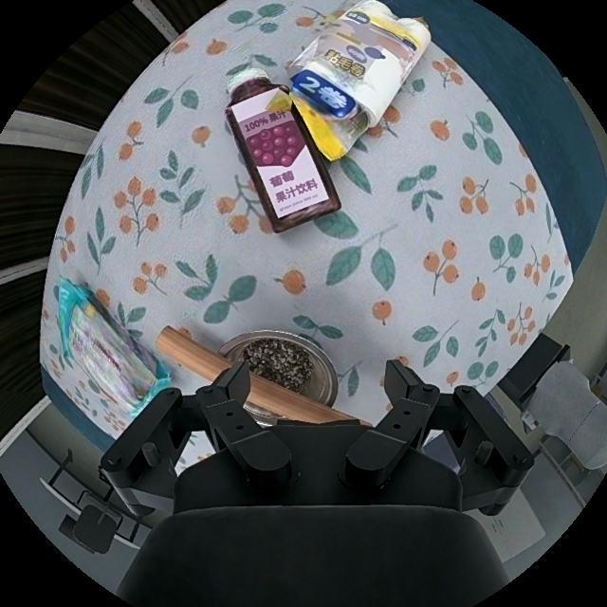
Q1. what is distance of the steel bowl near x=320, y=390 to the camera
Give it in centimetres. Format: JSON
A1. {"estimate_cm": 25.1}

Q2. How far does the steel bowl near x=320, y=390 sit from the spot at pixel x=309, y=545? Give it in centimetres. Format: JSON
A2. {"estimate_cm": 24.5}

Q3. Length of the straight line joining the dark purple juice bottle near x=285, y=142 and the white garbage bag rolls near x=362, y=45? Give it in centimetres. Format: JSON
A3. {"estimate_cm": 13.2}

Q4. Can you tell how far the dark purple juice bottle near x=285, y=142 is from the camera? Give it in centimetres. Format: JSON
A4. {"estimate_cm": 16.2}

